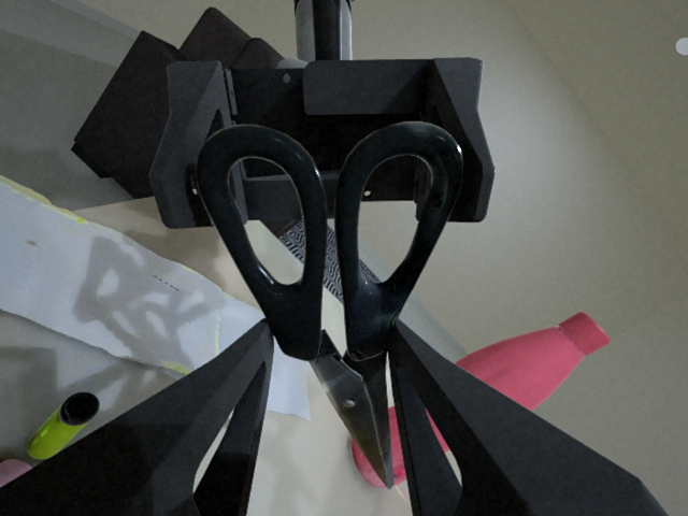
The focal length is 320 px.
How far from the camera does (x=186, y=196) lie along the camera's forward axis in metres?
0.088

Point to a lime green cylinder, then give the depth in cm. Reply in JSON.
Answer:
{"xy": [88, 409], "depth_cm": 18.7}

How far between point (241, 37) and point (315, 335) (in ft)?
5.460

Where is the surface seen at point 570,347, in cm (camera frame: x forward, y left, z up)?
(30.2, -21.4, -8.5)

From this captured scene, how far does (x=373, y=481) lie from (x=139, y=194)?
1521mm

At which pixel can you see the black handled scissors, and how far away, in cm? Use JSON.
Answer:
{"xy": [376, 319], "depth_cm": 10.4}

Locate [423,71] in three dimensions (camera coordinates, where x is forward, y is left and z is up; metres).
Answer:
(0.131, -0.032, 0.077)

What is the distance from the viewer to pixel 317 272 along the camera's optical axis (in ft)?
0.312

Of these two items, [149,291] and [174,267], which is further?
[174,267]

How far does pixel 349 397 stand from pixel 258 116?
13.6 cm

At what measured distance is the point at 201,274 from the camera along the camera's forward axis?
1.290 ft

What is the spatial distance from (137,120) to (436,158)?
63.67 inches

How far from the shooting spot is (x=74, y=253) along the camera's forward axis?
28.2 centimetres

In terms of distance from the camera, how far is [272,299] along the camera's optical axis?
0.100 metres

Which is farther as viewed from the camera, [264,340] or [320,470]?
[320,470]

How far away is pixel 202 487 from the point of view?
3.25 inches

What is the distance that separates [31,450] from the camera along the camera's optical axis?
18.3cm

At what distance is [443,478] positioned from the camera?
85 mm

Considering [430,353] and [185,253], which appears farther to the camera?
[185,253]
